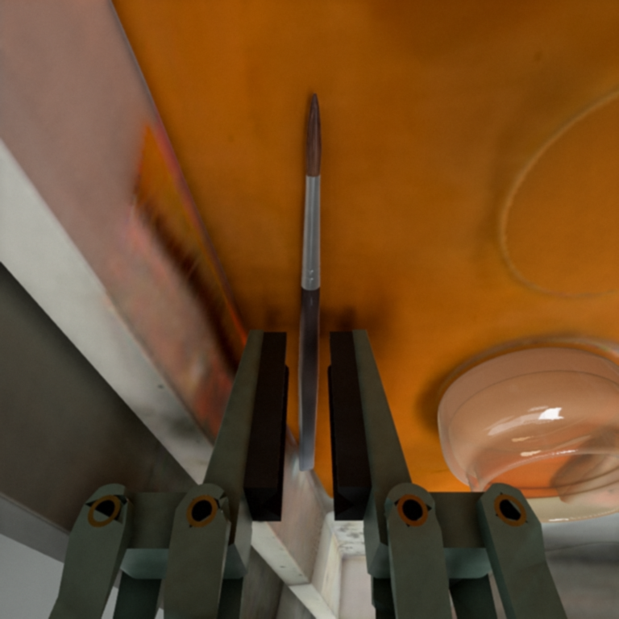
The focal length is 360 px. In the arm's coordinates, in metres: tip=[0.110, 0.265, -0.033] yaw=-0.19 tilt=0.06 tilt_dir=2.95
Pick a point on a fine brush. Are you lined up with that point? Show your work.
Fine brush: at (307, 314)
Going straight down, the gripper lands at: (309, 337)
Offset right in the image ≈ -0.001 m
Offset up in the image ≈ 0.011 m
Image right, in the arm's axes = (cos(yaw), sin(yaw)) = (cos(-0.19), sin(-0.19)) = (0.982, -0.189)
Image up, in the arm's axes = (-sin(yaw), cos(yaw)) = (0.189, 0.982)
Move = offset right × image right + offset up × image up = -0.001 × (0.982, -0.189) + 0.011 × (0.189, 0.982) = (0.001, 0.011) m
Goal = tip + move = (0.110, 0.265) + (0.001, 0.011) = (0.111, 0.276) m
Distance to move = √(0.001² + 0.011²) = 0.011 m
Lined up (within 0.02 m)? 0.011 < 0.02, so yes
